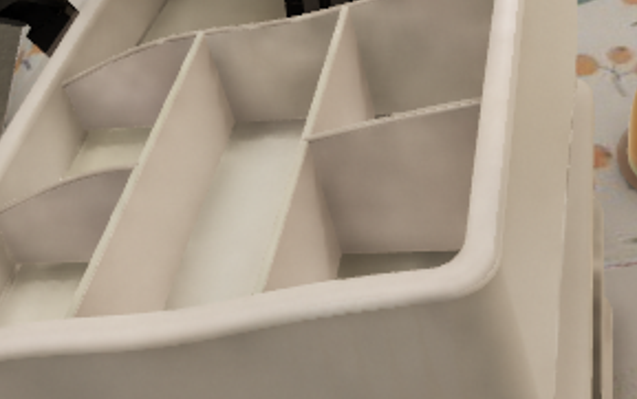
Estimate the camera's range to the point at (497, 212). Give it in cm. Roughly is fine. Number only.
22
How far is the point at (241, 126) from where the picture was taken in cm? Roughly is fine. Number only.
36
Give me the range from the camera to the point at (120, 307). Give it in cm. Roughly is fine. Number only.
28
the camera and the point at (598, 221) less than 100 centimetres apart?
Yes
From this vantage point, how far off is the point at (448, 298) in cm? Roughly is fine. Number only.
21
